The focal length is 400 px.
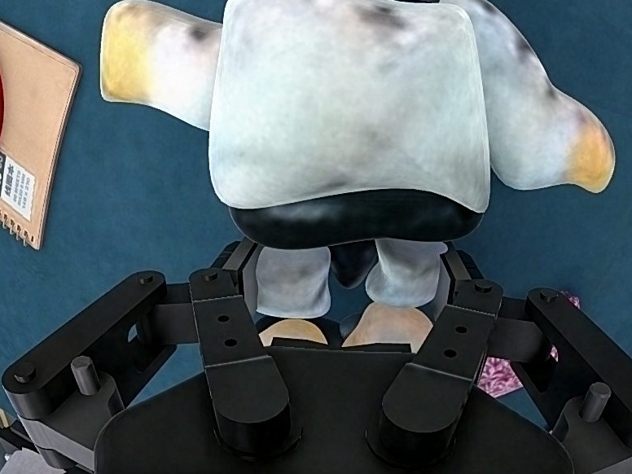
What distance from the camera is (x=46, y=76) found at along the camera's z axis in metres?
0.21

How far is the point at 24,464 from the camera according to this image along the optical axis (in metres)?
0.37

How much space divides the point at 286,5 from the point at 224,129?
3.5 cm

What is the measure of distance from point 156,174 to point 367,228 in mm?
167

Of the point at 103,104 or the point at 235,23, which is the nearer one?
the point at 235,23

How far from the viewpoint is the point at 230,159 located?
0.10 m

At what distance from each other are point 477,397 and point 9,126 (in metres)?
0.32

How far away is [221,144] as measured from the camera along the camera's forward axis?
0.336ft

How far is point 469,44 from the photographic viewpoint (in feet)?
0.29

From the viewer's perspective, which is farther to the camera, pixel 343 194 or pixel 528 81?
pixel 343 194

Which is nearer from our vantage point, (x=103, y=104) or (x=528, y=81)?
(x=528, y=81)

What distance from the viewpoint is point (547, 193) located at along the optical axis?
8.27 inches

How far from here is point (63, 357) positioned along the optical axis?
0.07m

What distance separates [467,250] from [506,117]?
0.14 meters

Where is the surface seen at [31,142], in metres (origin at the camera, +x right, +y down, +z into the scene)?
(-0.203, -0.058, 0.231)

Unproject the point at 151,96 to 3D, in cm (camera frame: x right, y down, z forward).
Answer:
(-5.2, -4.2, 11.3)

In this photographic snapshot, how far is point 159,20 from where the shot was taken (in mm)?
104
